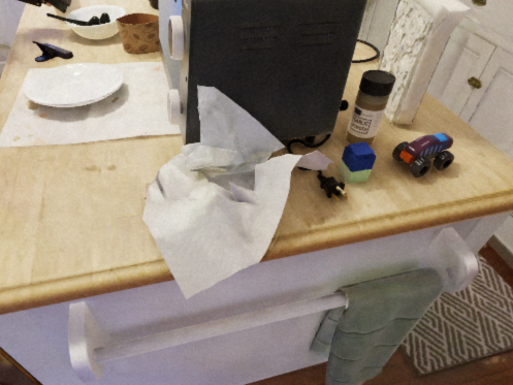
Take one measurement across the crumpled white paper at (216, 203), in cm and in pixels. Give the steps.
True size ≈ 15.8 cm
Edge pixels: (161, 169), (272, 237)
Apparent size = √((272 − 161)² + (237 − 169)²) = 130 px
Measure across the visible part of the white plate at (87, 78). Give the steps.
True size ≈ 17.1 cm
Edge pixels: (22, 91), (123, 78)
Apparent size = √((123 − 22)² + (91 − 78)²) = 102 px
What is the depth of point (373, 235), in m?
0.451
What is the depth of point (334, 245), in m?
0.443
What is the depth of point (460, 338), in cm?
131.0
